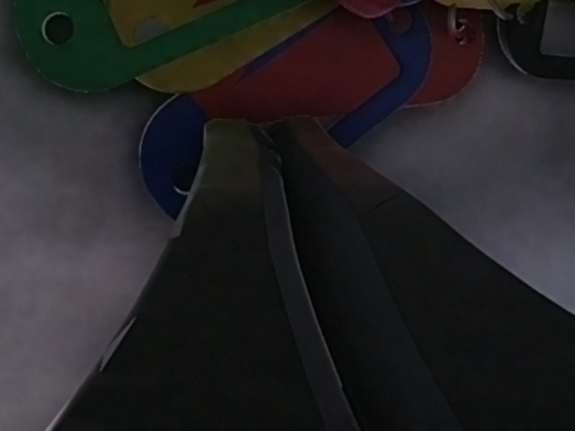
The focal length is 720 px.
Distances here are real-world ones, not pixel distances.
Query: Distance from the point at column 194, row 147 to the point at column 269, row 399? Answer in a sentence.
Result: Taking depth into account, the point at column 269, row 399 and the point at column 194, row 147 are 0.064 metres apart.
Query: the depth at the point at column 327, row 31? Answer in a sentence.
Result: The point at column 327, row 31 lies at roughly 0.098 metres from the camera.
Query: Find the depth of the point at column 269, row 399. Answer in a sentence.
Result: The distance between the lens and the point at column 269, row 399 is 0.037 metres.
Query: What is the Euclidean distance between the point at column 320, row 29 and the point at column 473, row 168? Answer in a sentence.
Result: The distance of the point at column 320, row 29 from the point at column 473, row 168 is about 0.035 metres.
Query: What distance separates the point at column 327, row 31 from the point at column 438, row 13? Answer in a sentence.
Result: The direct distance between the point at column 327, row 31 and the point at column 438, row 13 works out to 0.018 metres.
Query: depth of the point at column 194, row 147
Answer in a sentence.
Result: From where the picture was taken, the point at column 194, row 147 is about 0.097 metres away.
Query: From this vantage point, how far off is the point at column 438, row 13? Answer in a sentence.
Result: The depth of the point at column 438, row 13 is 0.102 metres.
